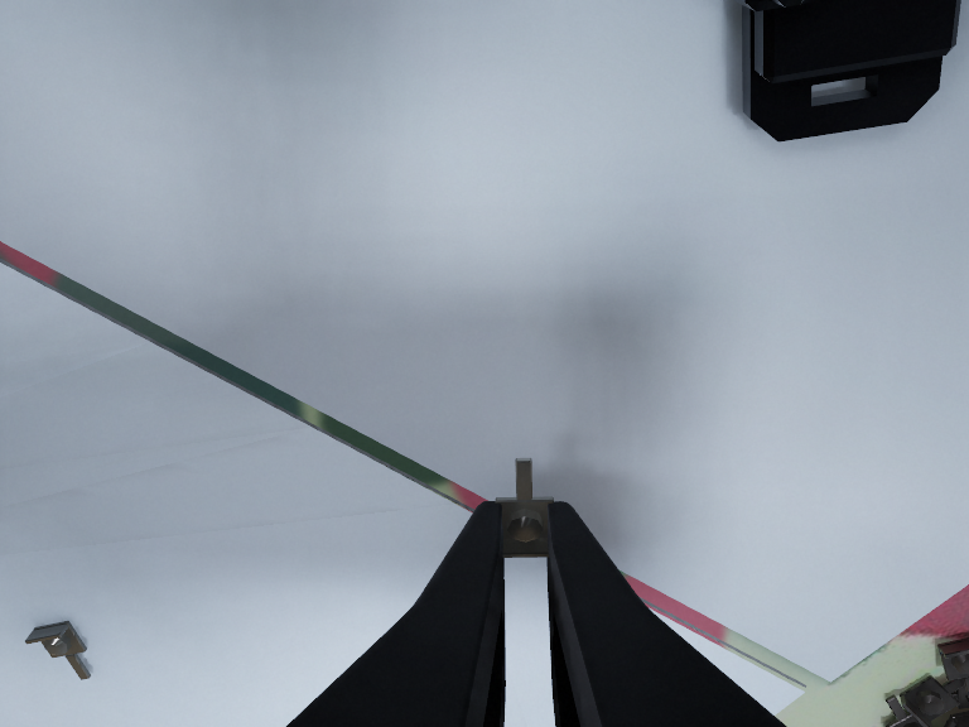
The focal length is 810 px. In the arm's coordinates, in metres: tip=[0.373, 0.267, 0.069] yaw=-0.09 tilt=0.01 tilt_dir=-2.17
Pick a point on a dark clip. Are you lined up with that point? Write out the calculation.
Dark clip: pixel (924, 703)
Where the gripper would land: (522, 437)
Gap right in the picture ≈ 0.082 m
Gap up in the picture ≈ -0.067 m
Picture right, in the arm's axes = (cos(yaw), sin(yaw)) = (cos(-0.09), sin(-0.09)) = (0.996, -0.090)
Picture up, in the arm's axes = (-sin(yaw), cos(yaw)) = (0.090, 0.996)
Move = gap right × picture right + gap up × picture up = 0.082 × (0.996, -0.090) + (-0.067) × (0.090, 0.996) = (0.076, -0.074) m
New position = tip + move = (0.373, 0.267) + (0.076, -0.074) = (0.449, 0.193) m
Length of the move = √(0.076² + (-0.074)²) = 0.106 m
Lined up (within 0.02 m)? 0.106 ≥ 0.02, so no
